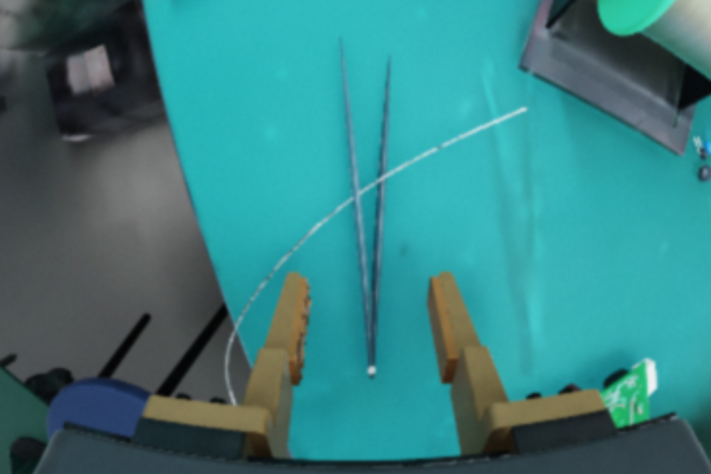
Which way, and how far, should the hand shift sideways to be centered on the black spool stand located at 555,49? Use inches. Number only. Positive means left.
-3.1

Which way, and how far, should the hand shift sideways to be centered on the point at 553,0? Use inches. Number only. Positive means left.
-3.0

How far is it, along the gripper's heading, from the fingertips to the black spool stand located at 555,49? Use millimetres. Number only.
61

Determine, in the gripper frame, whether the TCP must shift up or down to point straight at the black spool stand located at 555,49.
up

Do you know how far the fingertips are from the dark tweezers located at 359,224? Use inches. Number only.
1.2

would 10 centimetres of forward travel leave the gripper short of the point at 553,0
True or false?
false

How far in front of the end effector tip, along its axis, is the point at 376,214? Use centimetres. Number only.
3.1

